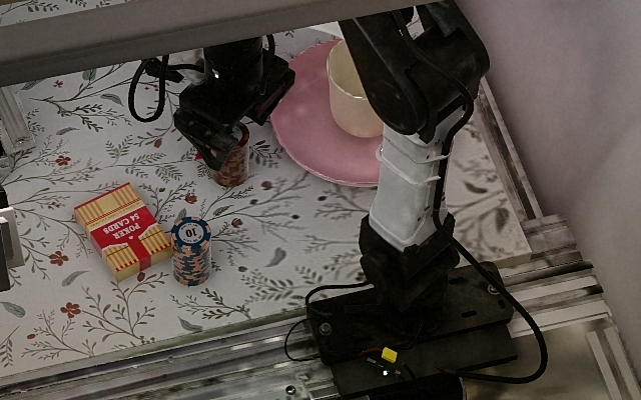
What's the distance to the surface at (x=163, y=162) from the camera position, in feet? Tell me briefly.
About 7.1 ft.
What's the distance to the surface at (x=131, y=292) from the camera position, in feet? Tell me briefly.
About 6.8 ft.
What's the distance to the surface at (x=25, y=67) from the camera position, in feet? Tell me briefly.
About 3.8 ft.
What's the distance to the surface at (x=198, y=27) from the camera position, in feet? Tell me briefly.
About 3.8 ft.
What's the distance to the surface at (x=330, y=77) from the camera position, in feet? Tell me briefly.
About 7.0 ft.
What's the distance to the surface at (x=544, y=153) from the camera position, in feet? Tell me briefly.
About 7.2 ft.
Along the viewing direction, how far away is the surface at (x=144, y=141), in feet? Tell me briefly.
7.2 ft, roughly.
